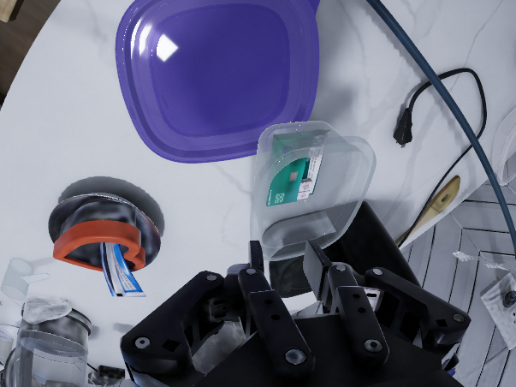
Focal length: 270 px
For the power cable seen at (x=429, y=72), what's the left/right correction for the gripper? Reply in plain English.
5.0 in to the right, approximately.
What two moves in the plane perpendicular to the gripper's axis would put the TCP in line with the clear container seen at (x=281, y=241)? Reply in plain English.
The sideways and vertical offset from the gripper's axis to the clear container seen at (x=281, y=241) is 0.8 in to the right and 1.8 in down.
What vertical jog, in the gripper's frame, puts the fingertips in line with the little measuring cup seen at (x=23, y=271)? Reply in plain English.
The TCP, moving up or down in the gripper's own frame to center on the little measuring cup seen at (x=23, y=271), needs to go 4.0 in down.
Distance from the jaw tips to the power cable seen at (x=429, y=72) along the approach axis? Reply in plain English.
1.2 in or so.
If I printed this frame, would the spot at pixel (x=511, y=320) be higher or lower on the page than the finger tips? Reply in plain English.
The spot at pixel (x=511, y=320) is lower in the frame.
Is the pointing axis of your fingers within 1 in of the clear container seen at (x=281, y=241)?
No.
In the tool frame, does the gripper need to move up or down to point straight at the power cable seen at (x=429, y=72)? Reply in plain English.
In the gripper's own frame, the vertical direction toward the power cable seen at (x=429, y=72) is up.
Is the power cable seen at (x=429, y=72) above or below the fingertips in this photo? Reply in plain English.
The power cable seen at (x=429, y=72) appears above the fingertips in the photo.
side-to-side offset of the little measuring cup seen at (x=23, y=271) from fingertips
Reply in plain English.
13.6 in to the left to line up with the little measuring cup seen at (x=23, y=271).
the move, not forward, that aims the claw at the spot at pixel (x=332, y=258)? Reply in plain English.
Shift 4.0 in to the right and 3.6 in down.
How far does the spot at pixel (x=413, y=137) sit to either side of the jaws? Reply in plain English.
Just about 7.9 in to the right.
